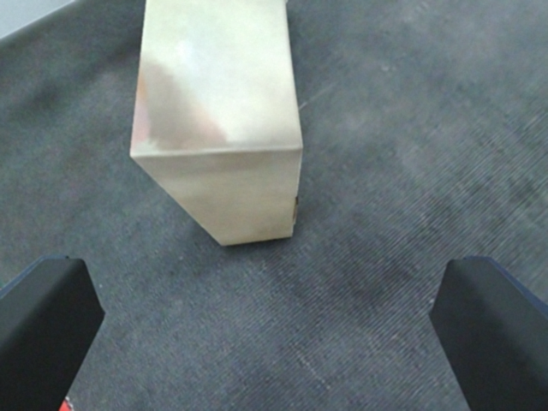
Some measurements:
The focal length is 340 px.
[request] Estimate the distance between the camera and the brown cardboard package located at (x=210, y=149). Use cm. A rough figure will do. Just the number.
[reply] 11
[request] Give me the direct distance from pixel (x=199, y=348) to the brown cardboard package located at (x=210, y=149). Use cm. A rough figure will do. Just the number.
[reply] 17
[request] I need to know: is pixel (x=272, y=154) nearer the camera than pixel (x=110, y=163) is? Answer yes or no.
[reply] yes
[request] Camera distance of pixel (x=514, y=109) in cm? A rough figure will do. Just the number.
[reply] 29
